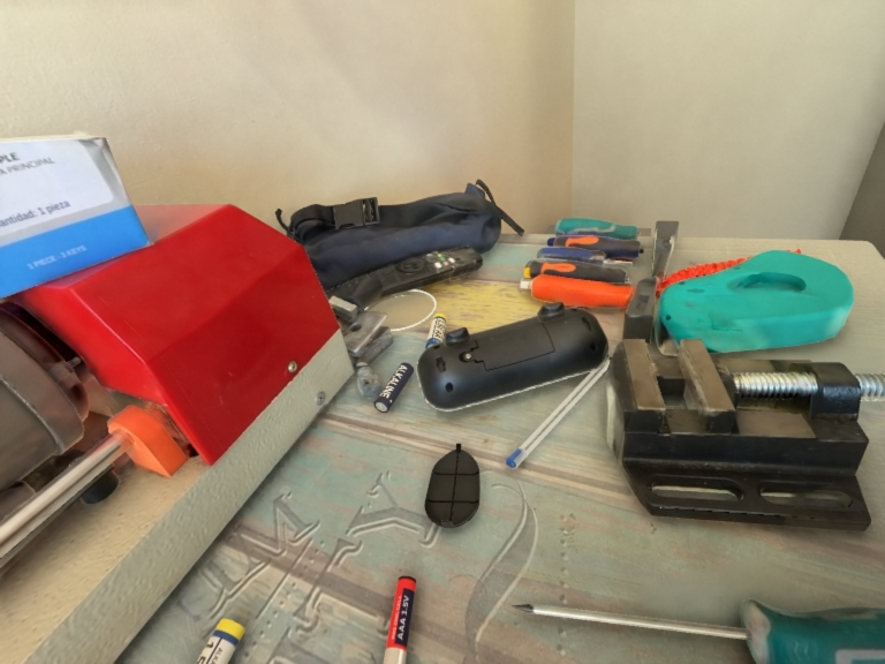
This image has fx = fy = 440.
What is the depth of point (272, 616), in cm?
24.1
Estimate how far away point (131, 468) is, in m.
0.28
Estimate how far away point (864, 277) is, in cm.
40.9
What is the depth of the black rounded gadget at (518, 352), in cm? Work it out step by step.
Real size ≈ 15.0 cm
Edge pixels: (418, 380), (602, 329)
Size in pixels = √((602 − 418)² + (380 − 329)²) = 191 px
Distance = focal length × real size ÷ size in pixels = 440 × 15.0 ÷ 191 = 34.6 cm
